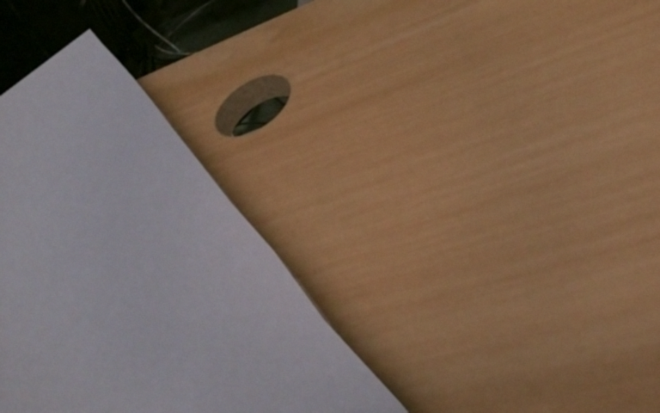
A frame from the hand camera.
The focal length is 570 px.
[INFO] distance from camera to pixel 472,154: 24.1cm
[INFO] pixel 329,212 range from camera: 25.5cm
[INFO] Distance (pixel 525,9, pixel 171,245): 20.7cm
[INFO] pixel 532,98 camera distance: 24.7cm
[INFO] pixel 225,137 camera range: 32.5cm
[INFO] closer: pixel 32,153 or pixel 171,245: pixel 171,245
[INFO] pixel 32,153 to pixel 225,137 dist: 13.6cm
